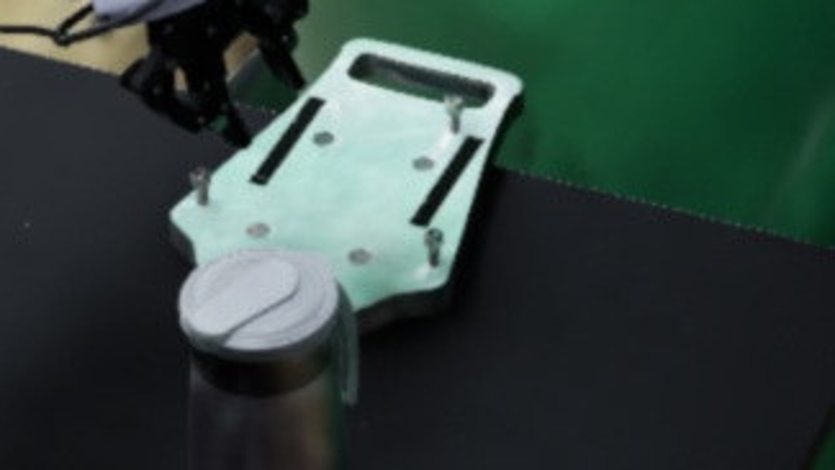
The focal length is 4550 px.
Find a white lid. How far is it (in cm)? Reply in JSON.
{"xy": [273, 281], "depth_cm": 248.7}
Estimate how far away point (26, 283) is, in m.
2.870
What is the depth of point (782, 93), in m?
2.833
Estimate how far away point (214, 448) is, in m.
2.506
